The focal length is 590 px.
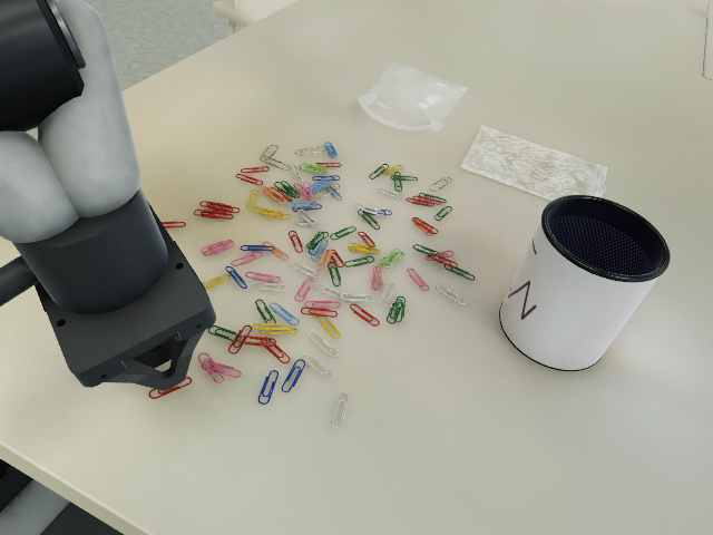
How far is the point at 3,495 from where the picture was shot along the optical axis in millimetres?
1074

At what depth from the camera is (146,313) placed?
0.264 m

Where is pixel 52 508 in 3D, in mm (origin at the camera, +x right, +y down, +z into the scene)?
(-573, 456, 1107)

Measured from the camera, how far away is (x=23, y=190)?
0.724 ft

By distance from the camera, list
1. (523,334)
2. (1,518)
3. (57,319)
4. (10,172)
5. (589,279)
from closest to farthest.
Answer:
(10,172) → (57,319) → (589,279) → (523,334) → (1,518)

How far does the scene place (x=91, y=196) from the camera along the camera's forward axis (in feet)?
0.763

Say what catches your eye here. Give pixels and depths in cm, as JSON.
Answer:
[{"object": "translucent plastic bag", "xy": [407, 103], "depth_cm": 67.8}, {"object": "clear plastic zip bag", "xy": [496, 158], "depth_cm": 61.8}, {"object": "white bin cup", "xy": [573, 241], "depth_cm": 44.5}]

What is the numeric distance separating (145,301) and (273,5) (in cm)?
155.0

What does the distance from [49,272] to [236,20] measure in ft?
4.900

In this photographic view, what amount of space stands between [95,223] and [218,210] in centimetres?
26.1

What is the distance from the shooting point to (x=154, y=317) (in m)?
0.263

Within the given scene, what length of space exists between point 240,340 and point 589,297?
0.230 metres

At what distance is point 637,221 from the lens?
409 millimetres

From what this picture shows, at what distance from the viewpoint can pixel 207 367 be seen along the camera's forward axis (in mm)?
381

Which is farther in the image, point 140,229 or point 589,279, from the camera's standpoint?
point 589,279

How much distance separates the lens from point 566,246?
1.474 ft

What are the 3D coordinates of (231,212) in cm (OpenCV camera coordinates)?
(-10.7, -4.7, 49.9)

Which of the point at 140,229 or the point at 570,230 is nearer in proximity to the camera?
the point at 140,229
